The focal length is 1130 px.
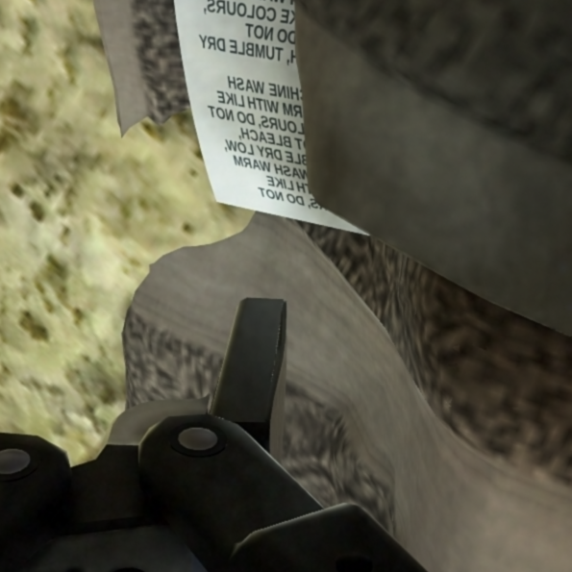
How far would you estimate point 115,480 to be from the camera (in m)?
0.119

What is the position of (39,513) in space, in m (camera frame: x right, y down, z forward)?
(-0.023, 0.021, 0.107)

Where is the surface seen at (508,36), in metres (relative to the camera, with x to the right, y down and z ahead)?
(0.021, -0.023, 0.106)

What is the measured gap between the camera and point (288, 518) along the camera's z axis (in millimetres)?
104

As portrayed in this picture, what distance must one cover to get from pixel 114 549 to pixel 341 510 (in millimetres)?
26

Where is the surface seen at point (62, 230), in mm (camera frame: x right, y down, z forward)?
(-47, -12, 237)

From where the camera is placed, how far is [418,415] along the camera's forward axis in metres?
0.166

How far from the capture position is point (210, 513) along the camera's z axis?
0.343 ft

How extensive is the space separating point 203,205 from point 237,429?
108 mm

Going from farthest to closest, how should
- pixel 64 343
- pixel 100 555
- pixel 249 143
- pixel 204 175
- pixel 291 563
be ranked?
pixel 64 343 > pixel 204 175 > pixel 249 143 > pixel 100 555 > pixel 291 563

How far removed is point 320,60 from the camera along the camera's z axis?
119 mm

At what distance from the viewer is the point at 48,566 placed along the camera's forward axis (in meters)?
0.110

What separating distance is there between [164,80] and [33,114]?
0.034 meters

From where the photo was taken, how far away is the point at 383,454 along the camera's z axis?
0.621 ft

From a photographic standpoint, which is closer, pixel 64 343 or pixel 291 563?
pixel 291 563

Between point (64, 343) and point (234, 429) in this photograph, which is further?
point (64, 343)

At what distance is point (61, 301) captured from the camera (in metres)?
0.244

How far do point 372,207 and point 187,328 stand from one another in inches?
4.48

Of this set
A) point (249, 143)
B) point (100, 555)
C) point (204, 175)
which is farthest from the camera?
point (204, 175)

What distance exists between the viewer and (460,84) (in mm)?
108

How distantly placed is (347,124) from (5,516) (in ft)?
0.167

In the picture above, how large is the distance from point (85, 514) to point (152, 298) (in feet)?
0.398
